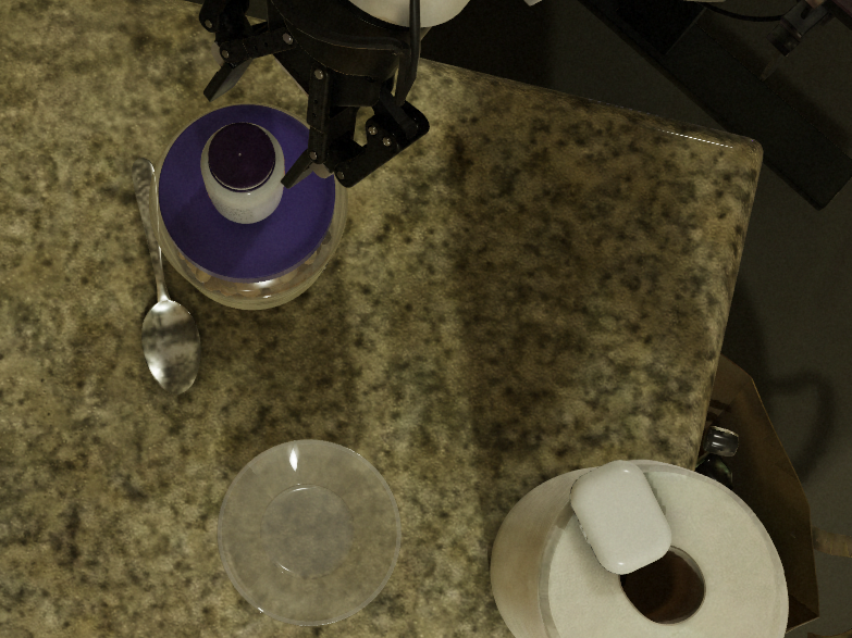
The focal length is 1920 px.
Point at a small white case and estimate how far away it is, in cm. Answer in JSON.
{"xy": [617, 530], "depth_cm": 105.9}
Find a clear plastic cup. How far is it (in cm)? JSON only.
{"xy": [287, 518], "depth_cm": 135.3}
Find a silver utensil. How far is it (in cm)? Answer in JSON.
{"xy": [168, 327], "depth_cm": 137.3}
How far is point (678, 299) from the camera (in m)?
1.379
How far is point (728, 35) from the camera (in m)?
2.392
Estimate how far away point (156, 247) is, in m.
1.371
